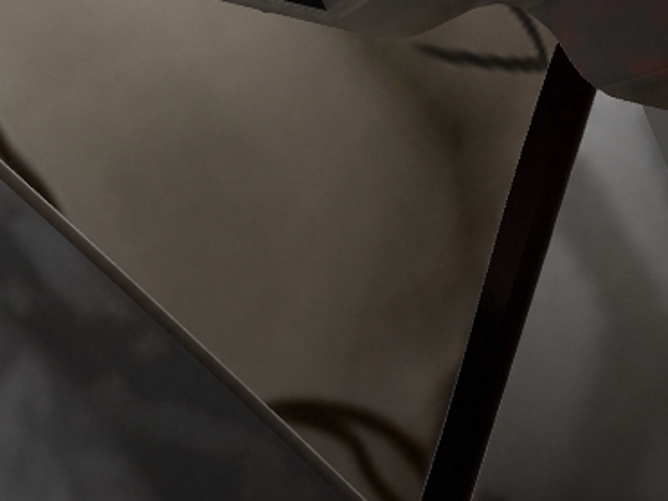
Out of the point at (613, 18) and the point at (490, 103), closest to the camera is the point at (613, 18).
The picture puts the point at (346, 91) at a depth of 79.8 cm.
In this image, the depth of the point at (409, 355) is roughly 80.8 cm.
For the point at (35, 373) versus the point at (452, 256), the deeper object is the point at (452, 256).
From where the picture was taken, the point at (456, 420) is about 86.7 cm away.
